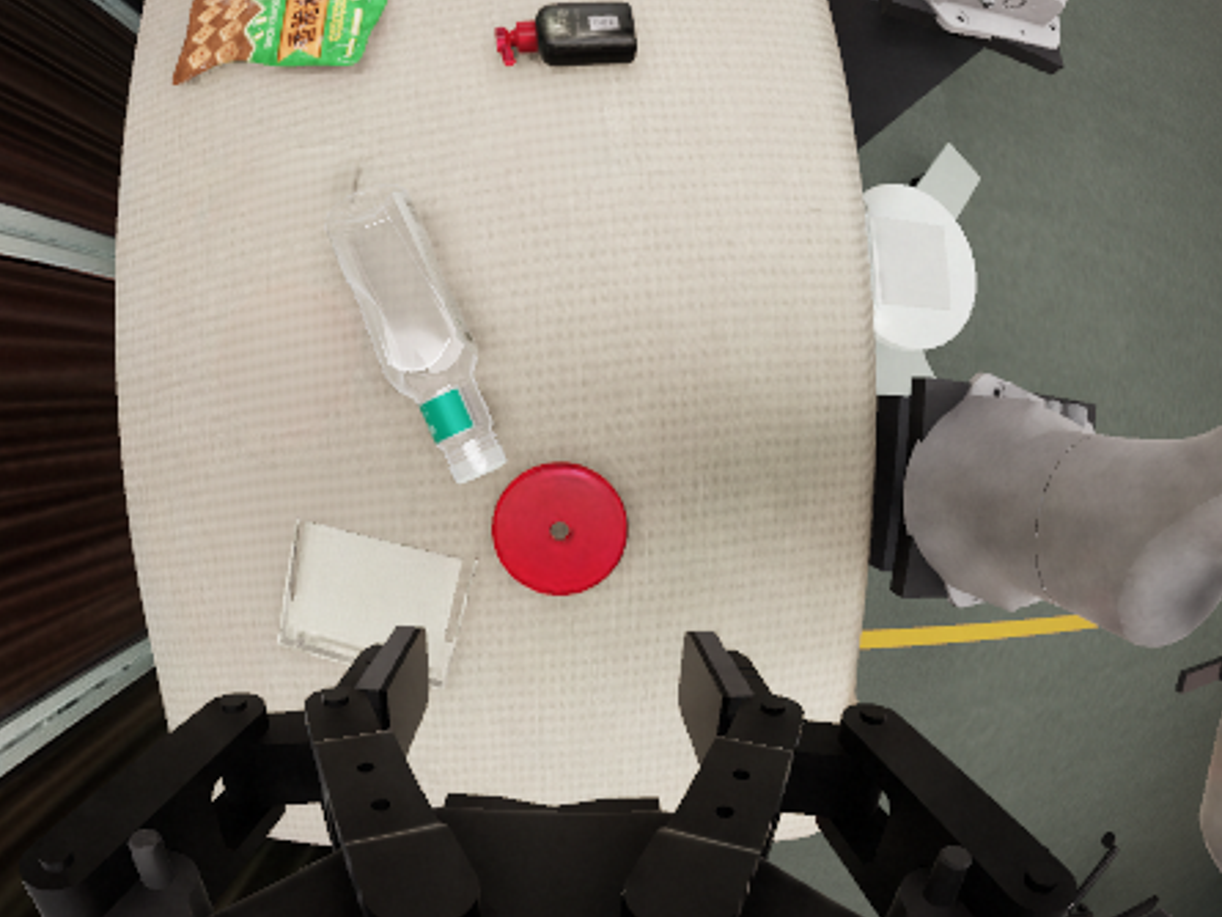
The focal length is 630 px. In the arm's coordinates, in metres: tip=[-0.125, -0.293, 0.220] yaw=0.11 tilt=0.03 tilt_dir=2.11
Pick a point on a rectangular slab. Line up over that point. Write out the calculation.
Rectangular slab: at (355, 597)
Spot straight below the gripper: (560, 493)
Error right in the picture ≈ -0.155 m
Error up in the picture ≈ -0.083 m
Picture right, in the arm's axes = (cos(yaw), sin(yaw)) = (cos(0.11), sin(0.11)) = (0.994, 0.110)
Picture up, in the arm's axes = (-sin(yaw), cos(yaw)) = (-0.110, 0.994)
Move = error right × picture right + error up × picture up = -0.155 × (0.994, 0.110) + (-0.083) × (-0.110, 0.994) = (-0.145, -0.100) m
New position = tip + move = (-0.125, -0.293) + (-0.145, -0.100) = (-0.270, -0.393) m
Distance to move = √((-0.145)² + (-0.100)²) = 0.176 m
Lined up already (within 0.02 m)? 0.176 ≥ 0.02, so no
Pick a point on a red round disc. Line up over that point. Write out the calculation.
Red round disc: at (523, 531)
Spot straight below the gripper: (560, 493)
Error right in the picture ≈ -0.026 m
Error up in the picture ≈ -0.027 m
Picture right, in the arm's axes = (cos(yaw), sin(yaw)) = (cos(0.11), sin(0.11)) = (0.994, 0.110)
Picture up, in the arm's axes = (-sin(yaw), cos(yaw)) = (-0.110, 0.994)
Move = error right × picture right + error up × picture up = -0.026 × (0.994, 0.110) + (-0.027) × (-0.110, 0.994) = (-0.023, -0.030) m
New position = tip + move = (-0.125, -0.293) + (-0.023, -0.030) = (-0.148, -0.323) m
Distance to move = √((-0.023)² + (-0.030)²) = 0.038 m
Lined up already (within 0.02 m)? 0.038 ≥ 0.02, so no
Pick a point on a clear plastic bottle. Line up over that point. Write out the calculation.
Clear plastic bottle: at (361, 223)
Spot straight below the gripper: (560, 493)
Error right in the picture ≈ -0.127 m
Error up in the picture ≈ 0.180 m
Picture right, in the arm's axes = (cos(yaw), sin(yaw)) = (cos(0.11), sin(0.11)) = (0.994, 0.110)
Picture up, in the arm's axes = (-sin(yaw), cos(yaw)) = (-0.110, 0.994)
Move = error right × picture right + error up × picture up = -0.127 × (0.994, 0.110) + 0.180 × (-0.110, 0.994) = (-0.146, 0.165) m
New position = tip + move = (-0.125, -0.293) + (-0.146, 0.165) = (-0.271, -0.128) m
Distance to move = √((-0.146)² + 0.165²) = 0.220 m
Lined up already (within 0.02 m)? 0.220 ≥ 0.02, so no
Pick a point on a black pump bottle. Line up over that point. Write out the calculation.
Black pump bottle: at (561, 26)
Spot straight below the gripper: (560, 493)
Error right in the picture ≈ 0.001 m
Error up in the picture ≈ 0.340 m
Picture right, in the arm's axes = (cos(yaw), sin(yaw)) = (cos(0.11), sin(0.11)) = (0.994, 0.110)
Picture up, in the arm's axes = (-sin(yaw), cos(yaw)) = (-0.110, 0.994)
Move = error right × picture right + error up × picture up = 0.001 × (0.994, 0.110) + 0.340 × (-0.110, 0.994) = (-0.036, 0.338) m
New position = tip + move = (-0.125, -0.293) + (-0.036, 0.338) = (-0.161, 0.045) m
Distance to move = √((-0.036)² + 0.338²) = 0.340 m
Lined up already (within 0.02 m)? 0.340 ≥ 0.02, so no
